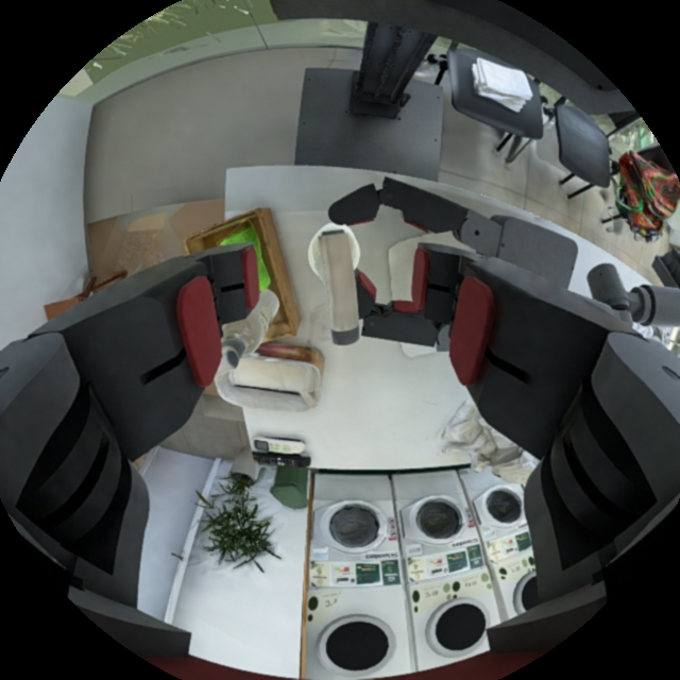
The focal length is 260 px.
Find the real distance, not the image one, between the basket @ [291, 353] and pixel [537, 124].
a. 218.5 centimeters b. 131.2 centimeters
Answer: b
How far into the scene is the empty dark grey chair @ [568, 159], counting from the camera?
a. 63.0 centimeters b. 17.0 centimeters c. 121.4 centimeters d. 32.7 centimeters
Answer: a
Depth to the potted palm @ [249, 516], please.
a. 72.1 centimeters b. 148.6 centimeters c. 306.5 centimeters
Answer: b
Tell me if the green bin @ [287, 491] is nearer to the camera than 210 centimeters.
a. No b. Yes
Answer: b
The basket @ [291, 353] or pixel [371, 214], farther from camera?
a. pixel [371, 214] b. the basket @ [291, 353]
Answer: b
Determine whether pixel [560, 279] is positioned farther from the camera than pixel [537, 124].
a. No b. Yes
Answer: a
